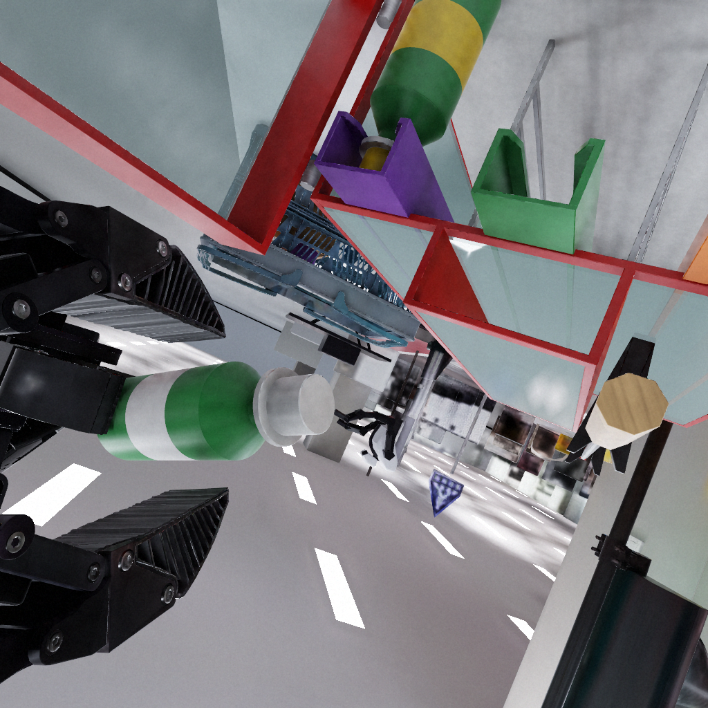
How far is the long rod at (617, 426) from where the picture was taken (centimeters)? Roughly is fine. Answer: 14 centimeters
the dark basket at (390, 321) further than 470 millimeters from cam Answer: Yes
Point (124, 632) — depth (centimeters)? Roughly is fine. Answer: 12 centimeters
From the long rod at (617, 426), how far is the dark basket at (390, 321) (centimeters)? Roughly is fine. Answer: 47 centimeters
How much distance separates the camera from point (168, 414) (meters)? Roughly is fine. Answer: 0.18 meters
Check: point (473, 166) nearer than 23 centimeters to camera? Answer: No
